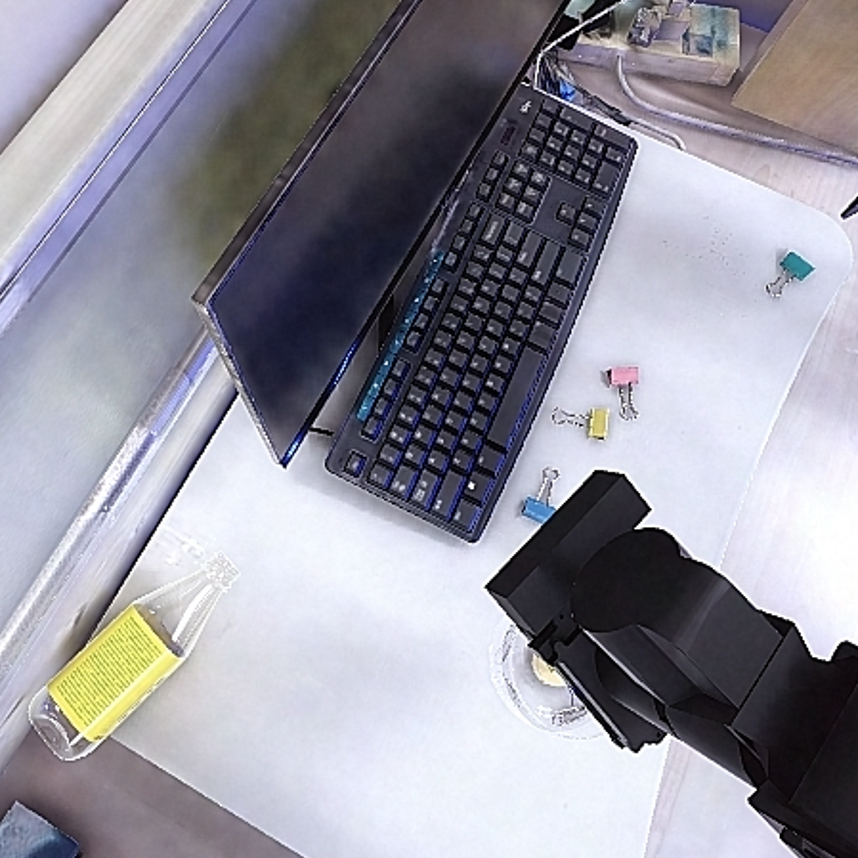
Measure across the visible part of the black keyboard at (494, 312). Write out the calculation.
Physical size ≈ 15.0 cm
Edges: (418, 274), (565, 347)
Apparent size = √((565 - 418)² + (347 - 274)²) = 164 px
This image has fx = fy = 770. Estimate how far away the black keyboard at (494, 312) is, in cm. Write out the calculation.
Distance = focal length · physical size / apparent size = 770 · 15.0 / 164 = 70.4 cm
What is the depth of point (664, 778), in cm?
64.3
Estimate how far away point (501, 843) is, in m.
0.57
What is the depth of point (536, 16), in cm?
63.3
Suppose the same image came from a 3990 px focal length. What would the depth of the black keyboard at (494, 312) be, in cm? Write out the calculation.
Distance = focal length · physical size / apparent size = 3990 · 15.0 / 164 = 364.9 cm
